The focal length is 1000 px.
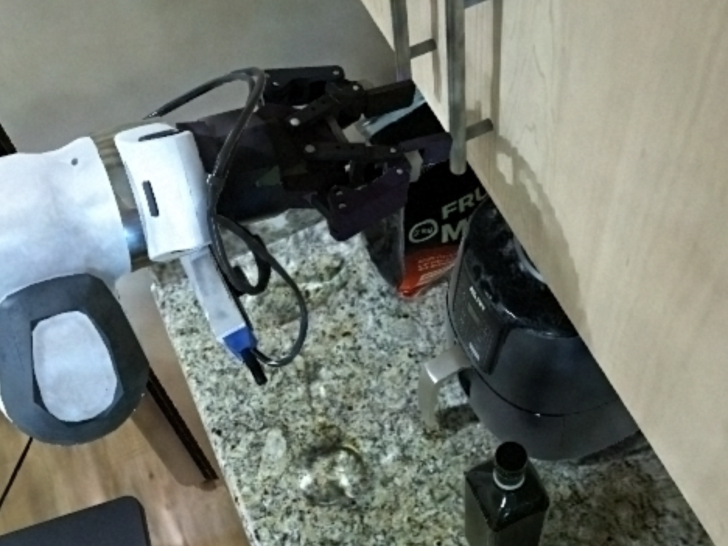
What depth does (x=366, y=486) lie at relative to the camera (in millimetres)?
1294

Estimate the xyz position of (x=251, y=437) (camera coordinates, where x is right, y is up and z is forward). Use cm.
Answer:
(-15.3, -22.3, 134.2)

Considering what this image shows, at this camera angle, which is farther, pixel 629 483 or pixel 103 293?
pixel 629 483

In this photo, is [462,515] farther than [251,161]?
Yes

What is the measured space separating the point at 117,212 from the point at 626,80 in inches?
11.37

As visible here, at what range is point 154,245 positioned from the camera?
23.02 inches

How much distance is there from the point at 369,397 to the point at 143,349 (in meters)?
0.765

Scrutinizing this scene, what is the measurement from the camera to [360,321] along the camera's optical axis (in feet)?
4.659

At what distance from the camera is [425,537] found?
1253 mm

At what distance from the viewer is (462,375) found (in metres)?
1.287

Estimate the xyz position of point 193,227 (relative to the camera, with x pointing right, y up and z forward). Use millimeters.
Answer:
(-94, 25, 549)

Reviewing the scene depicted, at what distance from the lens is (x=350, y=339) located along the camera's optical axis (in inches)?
55.35

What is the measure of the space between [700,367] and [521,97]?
0.206m

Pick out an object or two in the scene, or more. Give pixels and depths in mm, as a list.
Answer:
- air fryer (535, 430): 1178 mm
- dark green oil bottle (498, 539): 1068 mm

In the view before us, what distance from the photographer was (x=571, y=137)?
598mm

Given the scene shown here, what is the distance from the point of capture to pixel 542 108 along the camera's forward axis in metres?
0.623

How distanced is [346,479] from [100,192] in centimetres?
80.4
